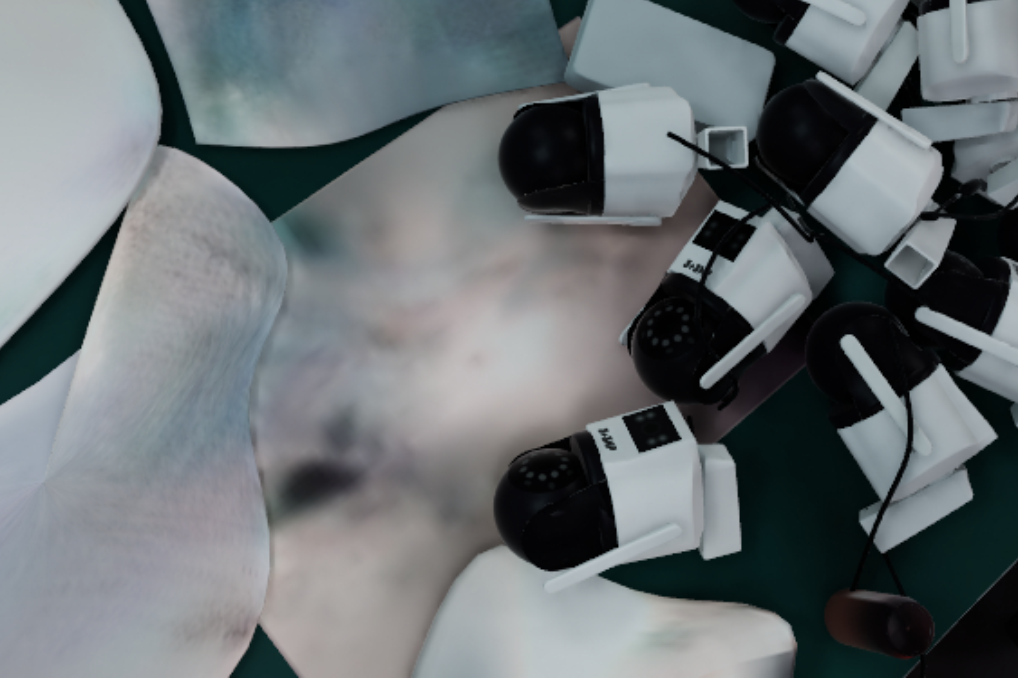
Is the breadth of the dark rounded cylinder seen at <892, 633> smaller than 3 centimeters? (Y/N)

N

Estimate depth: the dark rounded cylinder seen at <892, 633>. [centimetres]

95.7 centimeters from the camera.

